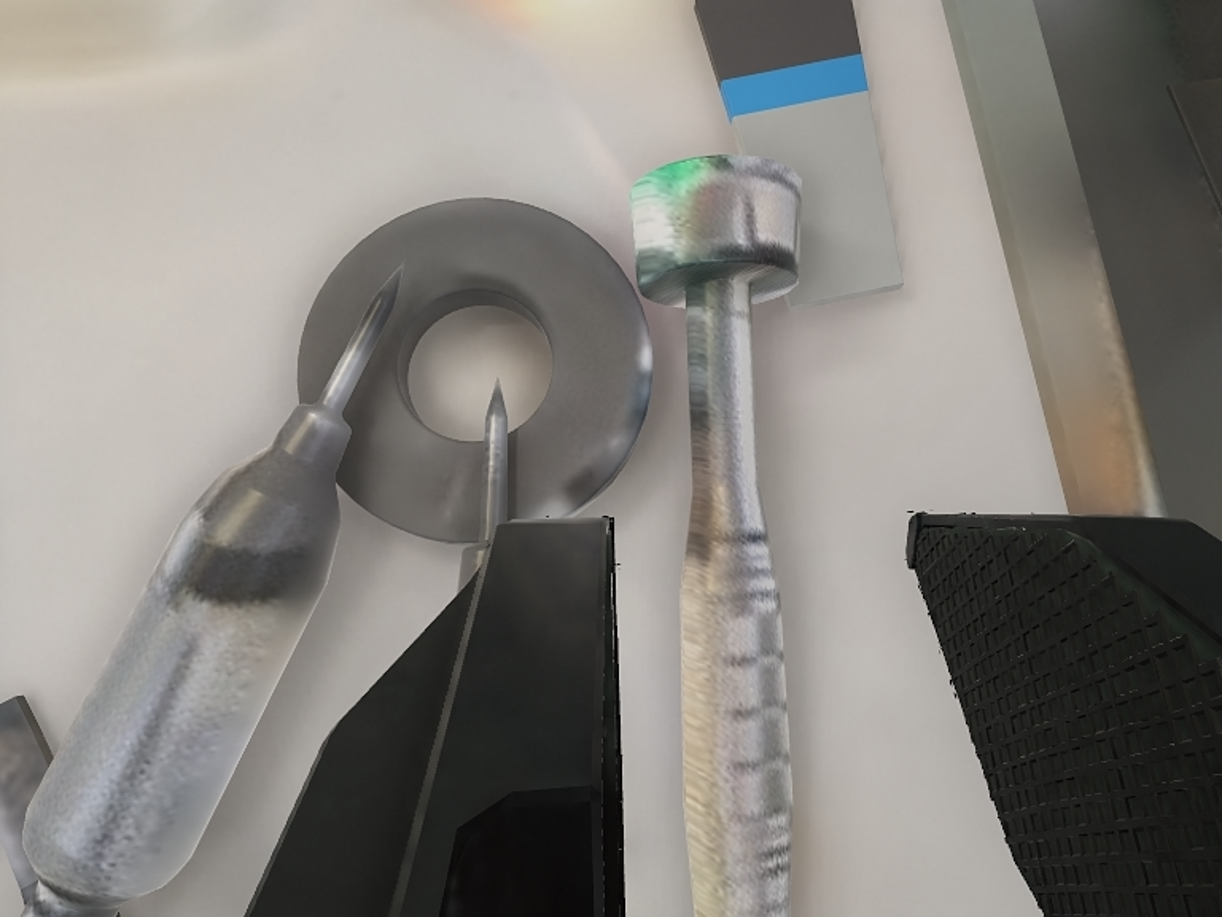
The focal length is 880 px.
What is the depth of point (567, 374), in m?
0.121
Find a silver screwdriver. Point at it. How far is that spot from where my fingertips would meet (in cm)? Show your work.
Where the fingertips would meet: at (745, 537), depth ≈ 8.7 cm
Silver screwdriver: at (182, 647), depth ≈ 10.2 cm
Ahead = object depth - fingertip depth = 10.2 - 8.7 = 1.5 cm
Right of the fingertips ≈ -6.3 cm
Down from the fingertips ≈ 1.4 cm
Straight-line distance = sqrt(ahead^2 + right^2 + down^2) = sqrt(1.5^2 + (-6.3)^2 + 1.4^2) = 6.6 cm
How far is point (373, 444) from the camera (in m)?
0.120
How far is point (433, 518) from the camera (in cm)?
11.8
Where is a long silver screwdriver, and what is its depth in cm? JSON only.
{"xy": [731, 241], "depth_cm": 10.8}
